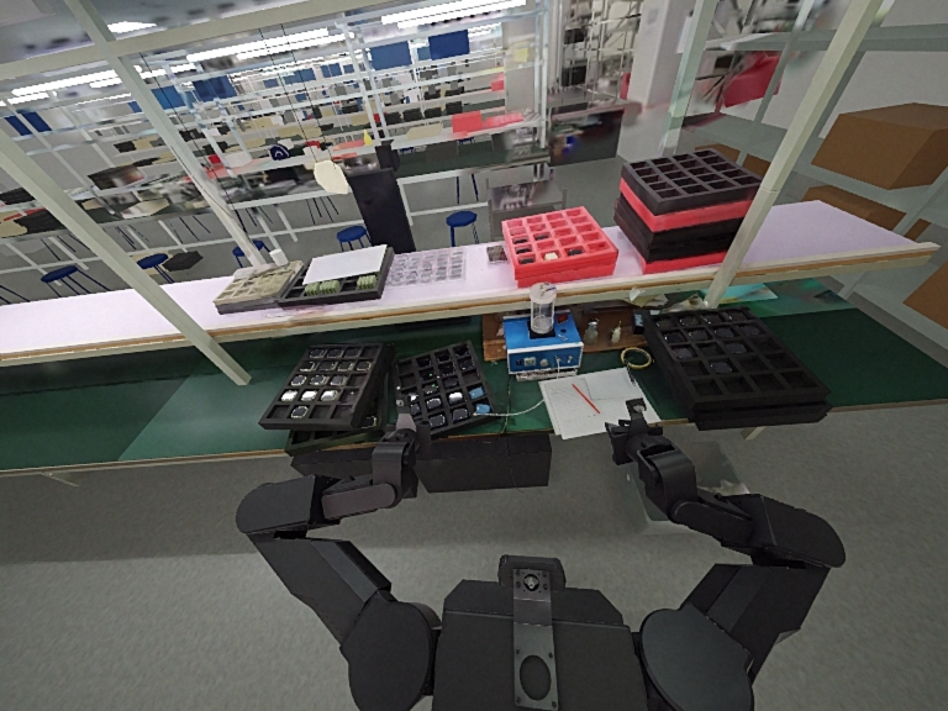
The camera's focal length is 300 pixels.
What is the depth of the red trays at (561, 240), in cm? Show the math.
Actual size ≈ 34.4 cm
Endpoints: (507, 250), (604, 233)
Apparent size = √((604 − 507)² + (250 − 233)²) = 98 px
Depth = focal length × actual size ÷ apparent size = 300 × 34.4 ÷ 98 = 105.3 cm
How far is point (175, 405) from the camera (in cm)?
119.7
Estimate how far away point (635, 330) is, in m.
1.110
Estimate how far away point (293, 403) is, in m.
0.970
